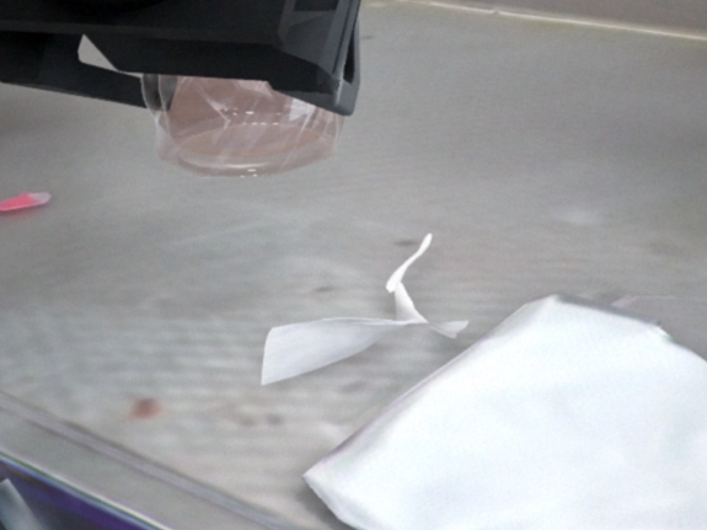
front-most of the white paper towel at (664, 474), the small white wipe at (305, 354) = the white paper towel
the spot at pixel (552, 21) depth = 828 millimeters
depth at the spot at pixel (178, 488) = 328 millimeters
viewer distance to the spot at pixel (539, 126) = 614 millimeters
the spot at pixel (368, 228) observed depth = 497 millimeters
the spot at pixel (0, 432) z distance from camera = 358 millimeters
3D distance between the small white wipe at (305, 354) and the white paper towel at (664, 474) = 127 millimeters
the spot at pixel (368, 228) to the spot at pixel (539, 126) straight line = 163 millimeters
